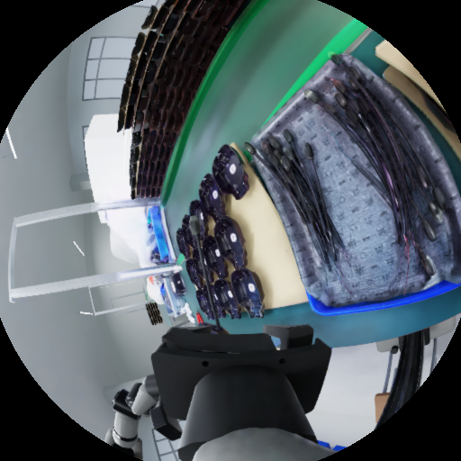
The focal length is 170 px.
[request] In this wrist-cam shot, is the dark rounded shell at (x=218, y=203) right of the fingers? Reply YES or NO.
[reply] NO
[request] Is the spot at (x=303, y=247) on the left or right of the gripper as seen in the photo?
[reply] right
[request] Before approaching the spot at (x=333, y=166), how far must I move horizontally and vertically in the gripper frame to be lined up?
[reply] right: 5.5 inches, up: 8.1 inches
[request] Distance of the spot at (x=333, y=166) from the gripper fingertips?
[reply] 9.8 inches
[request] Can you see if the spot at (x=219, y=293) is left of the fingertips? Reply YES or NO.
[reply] YES
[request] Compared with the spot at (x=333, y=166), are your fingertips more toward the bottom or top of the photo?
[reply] bottom
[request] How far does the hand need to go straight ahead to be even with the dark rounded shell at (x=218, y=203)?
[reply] 9.5 inches
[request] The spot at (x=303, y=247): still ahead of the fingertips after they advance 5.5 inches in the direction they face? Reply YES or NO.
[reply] NO
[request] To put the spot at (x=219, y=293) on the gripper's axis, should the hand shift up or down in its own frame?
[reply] down
